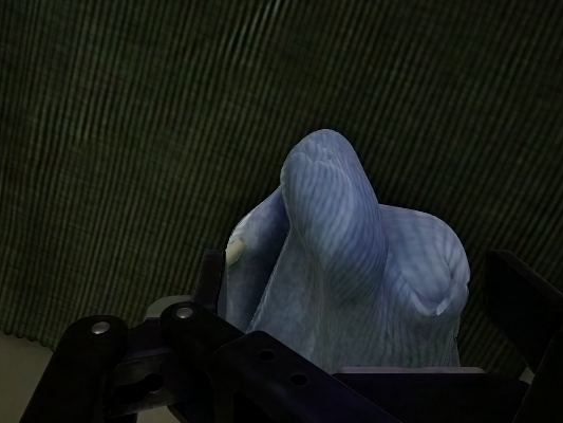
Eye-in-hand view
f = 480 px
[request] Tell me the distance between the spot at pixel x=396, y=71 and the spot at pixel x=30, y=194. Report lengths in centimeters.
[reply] 15.6 cm
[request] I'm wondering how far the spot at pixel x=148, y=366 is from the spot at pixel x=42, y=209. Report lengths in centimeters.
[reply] 12.3 cm
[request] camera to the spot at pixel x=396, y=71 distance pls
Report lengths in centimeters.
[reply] 17.0 cm
